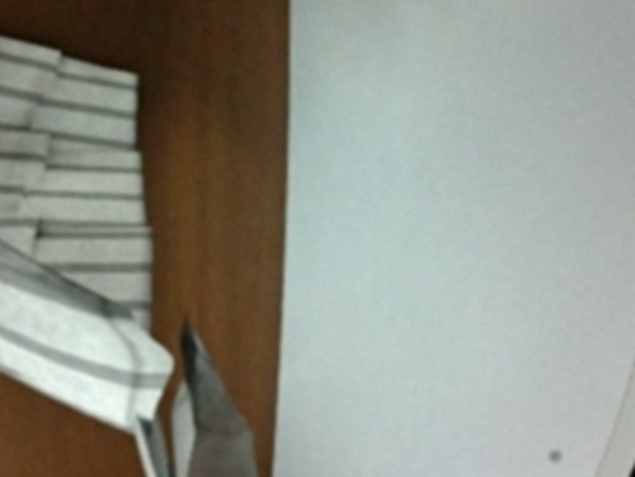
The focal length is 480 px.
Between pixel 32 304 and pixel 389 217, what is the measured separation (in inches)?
14.04

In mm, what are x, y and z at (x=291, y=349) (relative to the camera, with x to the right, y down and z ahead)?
(-28, 126, 532)

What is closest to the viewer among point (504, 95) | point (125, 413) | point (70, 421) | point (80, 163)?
point (125, 413)

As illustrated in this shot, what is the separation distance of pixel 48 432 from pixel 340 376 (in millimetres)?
291

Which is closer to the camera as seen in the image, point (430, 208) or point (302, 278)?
point (430, 208)

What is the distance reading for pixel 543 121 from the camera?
31.9 cm

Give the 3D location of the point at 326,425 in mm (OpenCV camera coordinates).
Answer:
(16, 207, 505)

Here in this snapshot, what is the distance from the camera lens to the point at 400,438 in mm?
438

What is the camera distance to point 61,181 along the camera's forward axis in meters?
0.26

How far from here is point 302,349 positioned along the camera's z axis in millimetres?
519

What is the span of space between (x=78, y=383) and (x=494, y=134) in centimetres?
33.2

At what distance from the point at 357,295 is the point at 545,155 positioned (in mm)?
220

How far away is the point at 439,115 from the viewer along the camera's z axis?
37.7 cm

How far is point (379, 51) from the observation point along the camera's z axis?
405mm

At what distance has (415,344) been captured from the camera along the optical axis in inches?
16.51

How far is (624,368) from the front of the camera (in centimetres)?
29.4

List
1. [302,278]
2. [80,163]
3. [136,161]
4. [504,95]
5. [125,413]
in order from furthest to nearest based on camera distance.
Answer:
[302,278]
[504,95]
[136,161]
[80,163]
[125,413]

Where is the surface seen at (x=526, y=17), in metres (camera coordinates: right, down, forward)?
(0.164, -0.160, 0.311)

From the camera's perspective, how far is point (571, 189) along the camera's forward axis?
0.31 meters

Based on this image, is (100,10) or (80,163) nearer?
(80,163)

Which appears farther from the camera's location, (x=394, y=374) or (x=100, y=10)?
(x=394, y=374)

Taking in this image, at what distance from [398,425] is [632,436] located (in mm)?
222

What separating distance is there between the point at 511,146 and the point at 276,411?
405mm
